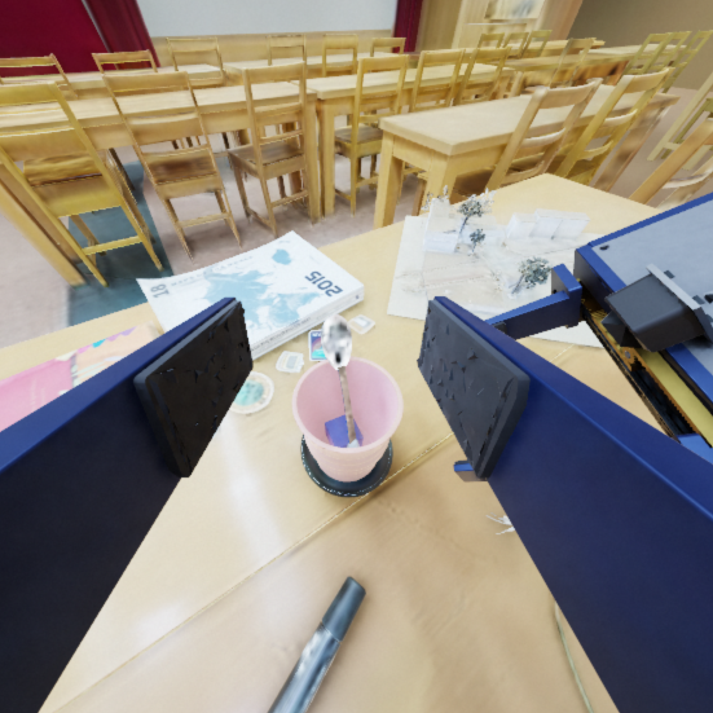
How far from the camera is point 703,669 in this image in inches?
0.92

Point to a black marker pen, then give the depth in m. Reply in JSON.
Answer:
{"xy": [324, 654], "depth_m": 0.169}

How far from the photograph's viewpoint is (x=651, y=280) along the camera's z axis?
0.122 m

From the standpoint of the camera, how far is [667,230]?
0.164 meters

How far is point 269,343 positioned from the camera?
0.354m

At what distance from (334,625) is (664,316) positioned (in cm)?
26.1

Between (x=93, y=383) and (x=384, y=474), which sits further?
(x=384, y=474)

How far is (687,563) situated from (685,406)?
14.2 cm

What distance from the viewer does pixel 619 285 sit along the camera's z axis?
0.520 feet

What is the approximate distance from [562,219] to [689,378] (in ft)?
1.913

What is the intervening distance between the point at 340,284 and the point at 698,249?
1.129 feet

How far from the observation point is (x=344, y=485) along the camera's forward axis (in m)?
0.239

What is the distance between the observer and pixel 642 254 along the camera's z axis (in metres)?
0.163

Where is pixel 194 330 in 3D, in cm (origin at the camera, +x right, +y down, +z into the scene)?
(-3.9, -0.6, 6.0)

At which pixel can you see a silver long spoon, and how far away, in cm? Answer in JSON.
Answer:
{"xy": [339, 356], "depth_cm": 20.8}

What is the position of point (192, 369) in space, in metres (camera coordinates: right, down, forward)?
(-0.037, 0.003, 0.054)

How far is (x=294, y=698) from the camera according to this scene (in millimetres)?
154

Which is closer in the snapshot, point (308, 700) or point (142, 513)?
point (142, 513)

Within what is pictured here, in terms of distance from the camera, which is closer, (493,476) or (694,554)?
(694,554)
